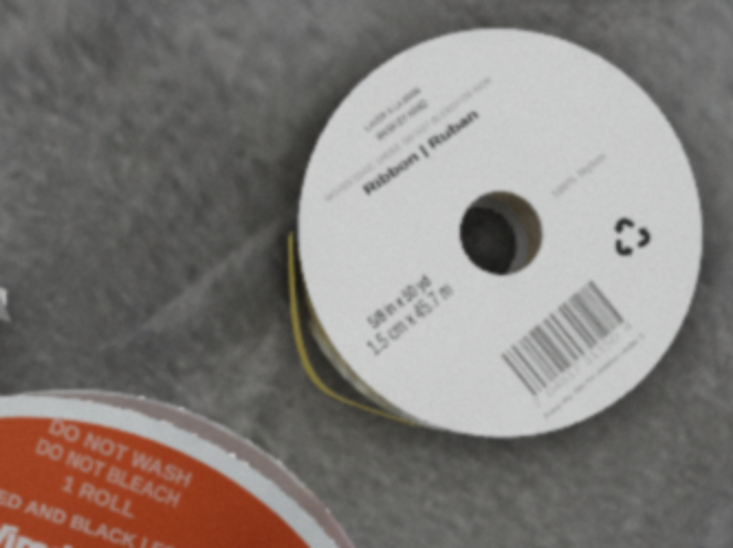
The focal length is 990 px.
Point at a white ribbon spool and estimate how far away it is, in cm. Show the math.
Pixel: (522, 152)
Edges: (448, 431), (550, 35)
Apparent size = sqrt((550 - 448)^2 + (431 - 35)^2) = 409 px
Real size ≈ 10.0 cm
Distance = focal length * real size / apparent size = 990 * 10.0 / 409 = 24.2 cm
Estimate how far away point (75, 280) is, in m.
0.257
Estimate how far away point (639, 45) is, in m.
0.263
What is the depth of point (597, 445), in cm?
26.3
